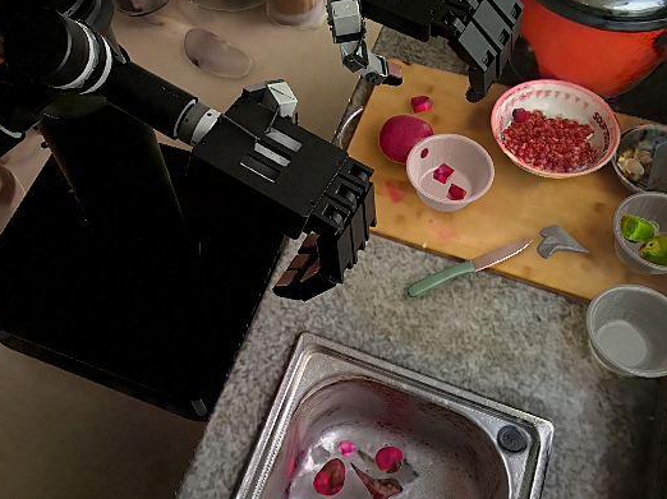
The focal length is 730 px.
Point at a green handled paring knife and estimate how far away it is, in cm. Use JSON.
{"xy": [465, 266], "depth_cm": 106.1}
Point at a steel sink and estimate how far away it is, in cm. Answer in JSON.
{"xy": [460, 458], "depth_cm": 107.4}
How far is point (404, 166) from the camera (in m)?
1.167
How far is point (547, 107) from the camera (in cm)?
117.2
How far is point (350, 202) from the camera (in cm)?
71.0
